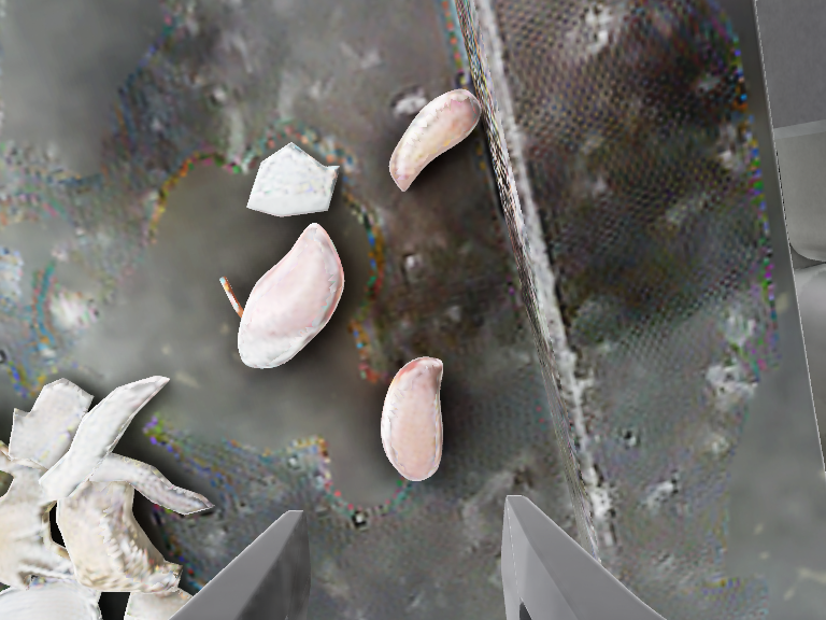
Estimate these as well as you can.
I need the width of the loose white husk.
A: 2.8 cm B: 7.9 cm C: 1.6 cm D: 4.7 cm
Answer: C
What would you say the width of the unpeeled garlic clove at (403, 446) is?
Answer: 1.4 cm.
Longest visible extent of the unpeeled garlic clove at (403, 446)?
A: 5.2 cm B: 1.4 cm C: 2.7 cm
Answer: C
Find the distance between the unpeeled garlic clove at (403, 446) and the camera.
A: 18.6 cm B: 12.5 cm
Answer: B
